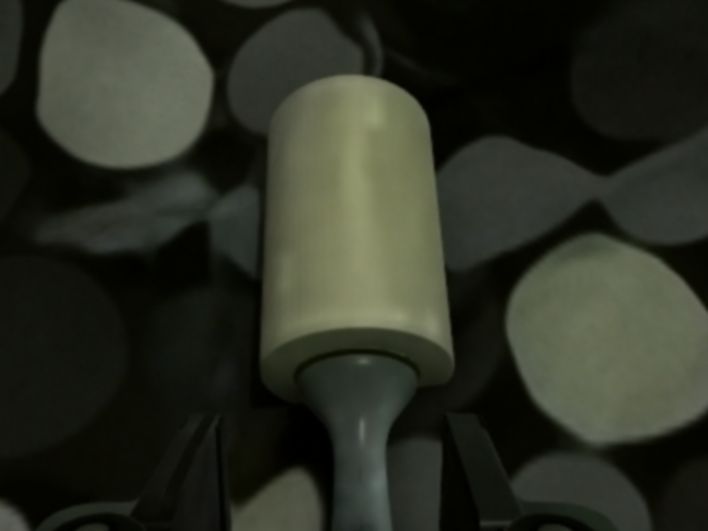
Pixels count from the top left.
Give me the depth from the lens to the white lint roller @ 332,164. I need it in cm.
roughly 22.1 cm

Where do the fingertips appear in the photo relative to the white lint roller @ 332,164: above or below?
below

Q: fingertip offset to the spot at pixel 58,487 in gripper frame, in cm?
9.0 cm to the left, 5.0 cm down, 8.3 cm forward

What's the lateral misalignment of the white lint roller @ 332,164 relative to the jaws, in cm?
0.3 cm to the left

